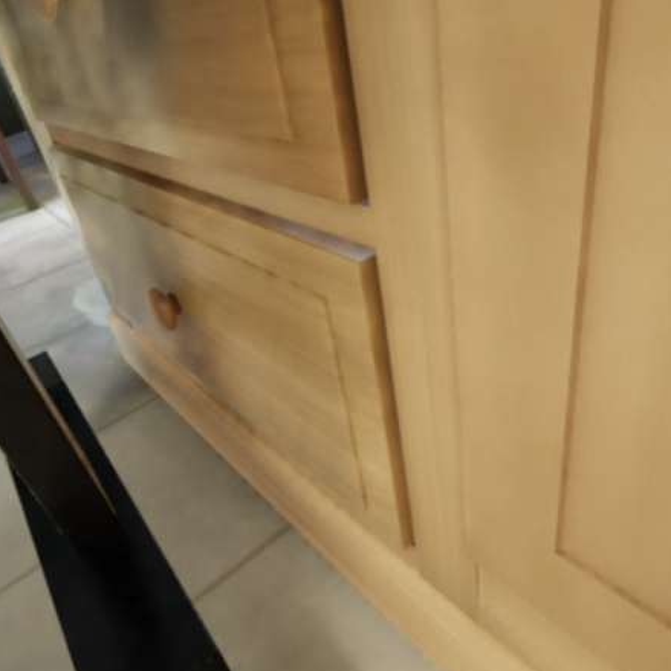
Would the point at 385,558 be more than 100 cm from the camera in this shot?
Nope
What is the distance between the camera and the point at 561,648? Answer in cm.
30.0
how far the point at 587,555 from the point at 167,667
Answer in cm.
24.5
Find the depth of the point at 587,555. Answer in cm.
24.4
